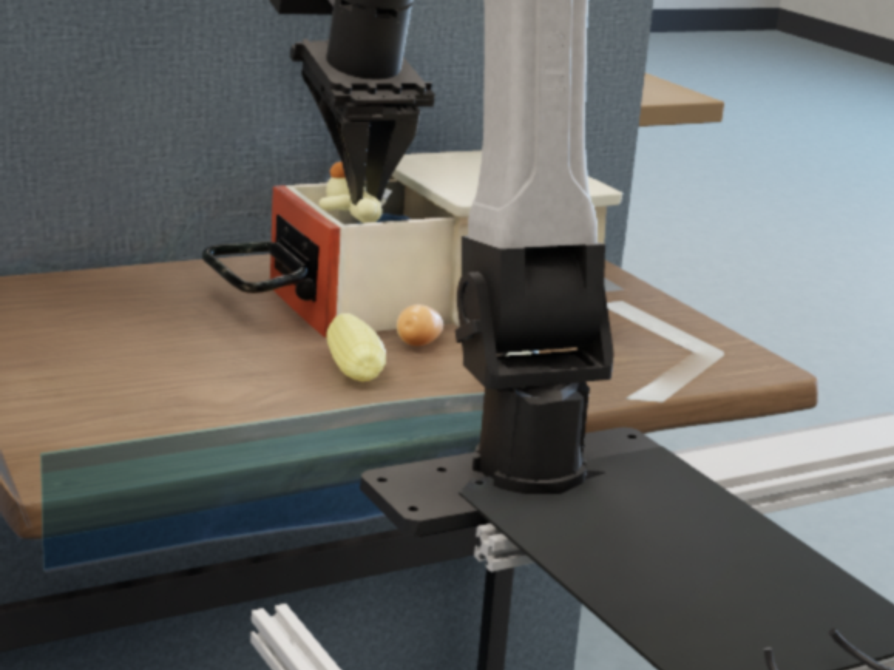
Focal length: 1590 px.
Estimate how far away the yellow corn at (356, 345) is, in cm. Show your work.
True span ≈ 3.6 cm
Edges: (338, 364), (372, 330)
Apparent span = √((372 - 338)² + (364 - 330)²) = 48 px
Distance from the camera = focal length × true span / apparent span = 1590 × 3.6 / 48 = 119.2 cm
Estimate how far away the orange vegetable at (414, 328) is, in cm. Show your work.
True span ≈ 3.2 cm
Edges: (403, 340), (433, 310)
Apparent span = √((433 - 403)² + (340 - 310)²) = 42 px
Distance from the camera = focal length × true span / apparent span = 1590 × 3.2 / 42 = 121.1 cm
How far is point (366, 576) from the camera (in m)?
1.535
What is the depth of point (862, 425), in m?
1.084
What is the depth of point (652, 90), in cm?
212.8
